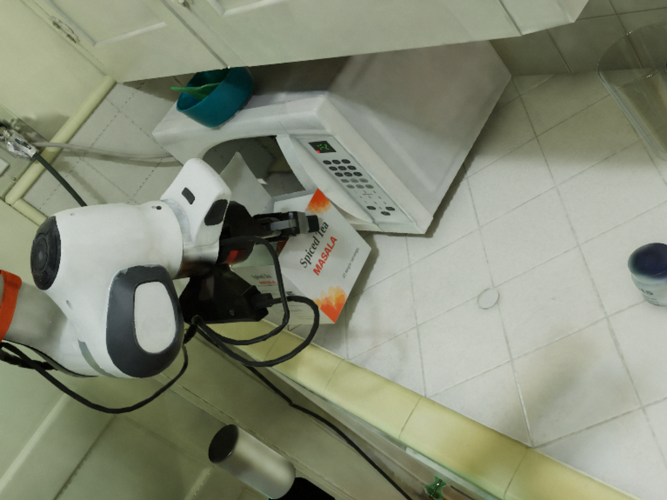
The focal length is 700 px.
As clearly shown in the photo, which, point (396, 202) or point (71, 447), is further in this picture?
point (71, 447)

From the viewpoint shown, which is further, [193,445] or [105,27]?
[193,445]

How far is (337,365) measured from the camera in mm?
920

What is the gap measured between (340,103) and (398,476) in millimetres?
1181

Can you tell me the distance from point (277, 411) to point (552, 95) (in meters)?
0.863

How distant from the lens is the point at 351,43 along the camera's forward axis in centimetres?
62.4

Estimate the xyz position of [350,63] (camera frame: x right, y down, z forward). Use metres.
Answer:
(0.020, -0.224, 0.841)

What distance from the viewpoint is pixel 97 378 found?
137.4 centimetres

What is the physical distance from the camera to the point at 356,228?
1.041m

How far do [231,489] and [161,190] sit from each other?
73.6cm

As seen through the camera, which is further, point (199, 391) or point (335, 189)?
point (199, 391)

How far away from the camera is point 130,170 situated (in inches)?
48.01

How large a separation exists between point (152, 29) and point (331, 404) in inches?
24.07

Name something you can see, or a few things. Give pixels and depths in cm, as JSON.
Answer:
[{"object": "black cord", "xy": [374, 464], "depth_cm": 161.0}]

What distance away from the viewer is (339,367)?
0.916 m

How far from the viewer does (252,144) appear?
3.212 ft

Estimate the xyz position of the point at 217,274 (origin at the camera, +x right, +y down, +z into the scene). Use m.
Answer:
(-0.127, 0.027, 0.767)

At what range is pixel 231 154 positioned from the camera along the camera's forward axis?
104.8cm
